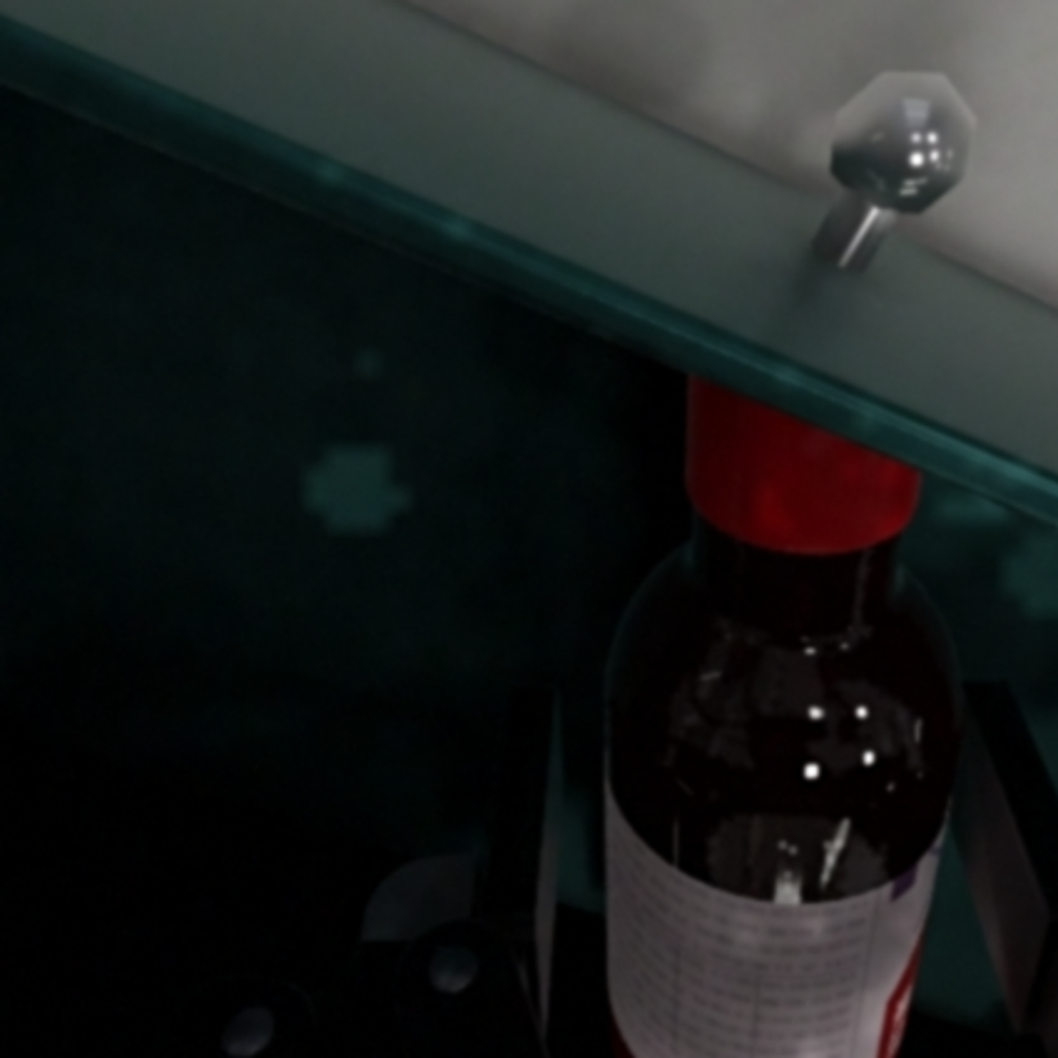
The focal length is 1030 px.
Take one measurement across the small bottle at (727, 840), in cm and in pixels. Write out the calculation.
Real span: about 4.0 cm
Edges: (605, 827), (938, 863)
Apparent span = sqrt((938 - 605)^2 + (863 - 827)^2) = 335 px
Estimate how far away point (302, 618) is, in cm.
15.0
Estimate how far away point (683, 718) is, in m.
0.110
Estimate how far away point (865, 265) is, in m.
0.099
